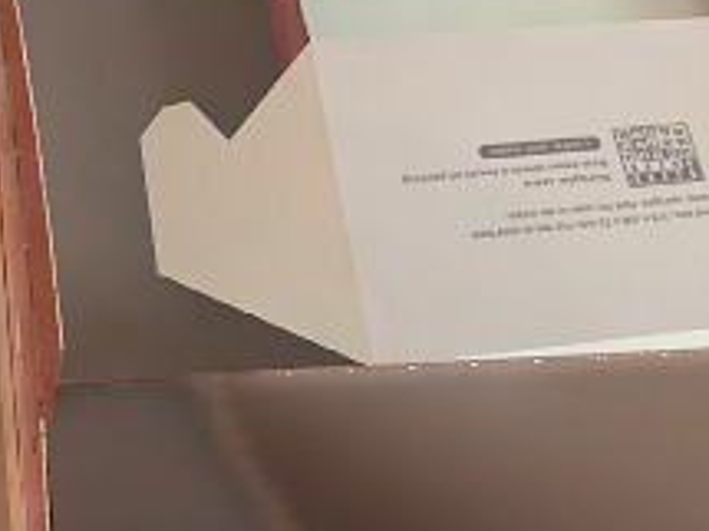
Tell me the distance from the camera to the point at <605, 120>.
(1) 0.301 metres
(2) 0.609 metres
2
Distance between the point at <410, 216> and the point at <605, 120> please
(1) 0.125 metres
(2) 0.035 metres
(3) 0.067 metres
3
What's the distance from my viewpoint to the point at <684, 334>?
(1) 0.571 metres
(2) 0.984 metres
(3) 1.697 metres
1
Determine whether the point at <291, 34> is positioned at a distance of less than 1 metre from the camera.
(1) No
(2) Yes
2
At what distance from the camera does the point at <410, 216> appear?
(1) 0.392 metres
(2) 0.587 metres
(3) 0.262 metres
2
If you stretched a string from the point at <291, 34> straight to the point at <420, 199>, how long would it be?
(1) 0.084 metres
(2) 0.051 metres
1
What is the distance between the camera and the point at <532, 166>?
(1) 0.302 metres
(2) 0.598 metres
2
